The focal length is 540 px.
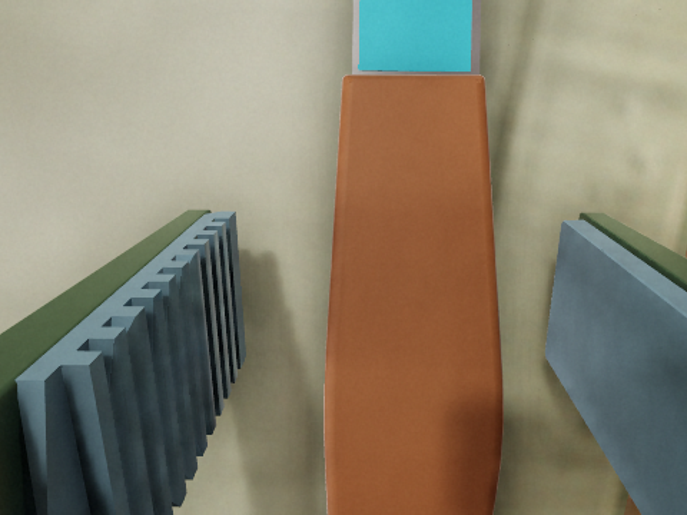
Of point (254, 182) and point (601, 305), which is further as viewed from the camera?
point (254, 182)

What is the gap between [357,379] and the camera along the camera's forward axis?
8.6cm

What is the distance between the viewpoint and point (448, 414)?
0.280ft

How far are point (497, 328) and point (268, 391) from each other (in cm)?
4.1

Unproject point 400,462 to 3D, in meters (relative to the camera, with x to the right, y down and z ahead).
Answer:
(0.009, 0.032, 0.086)

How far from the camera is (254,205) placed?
9.6 cm

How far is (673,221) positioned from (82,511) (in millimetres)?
95

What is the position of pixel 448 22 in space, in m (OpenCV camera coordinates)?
(0.017, -0.038, 0.087)

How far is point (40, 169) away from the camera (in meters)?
0.097

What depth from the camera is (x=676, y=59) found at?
0.299ft

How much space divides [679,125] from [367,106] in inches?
2.14

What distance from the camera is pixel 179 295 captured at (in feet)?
0.192

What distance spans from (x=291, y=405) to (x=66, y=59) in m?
0.072

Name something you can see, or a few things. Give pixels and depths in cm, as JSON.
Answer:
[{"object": "brown-handled knife", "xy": [394, 148], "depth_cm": 8.5}]

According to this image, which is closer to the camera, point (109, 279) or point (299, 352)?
point (109, 279)

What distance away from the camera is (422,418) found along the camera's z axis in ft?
0.280

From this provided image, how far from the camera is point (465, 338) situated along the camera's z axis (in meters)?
0.085
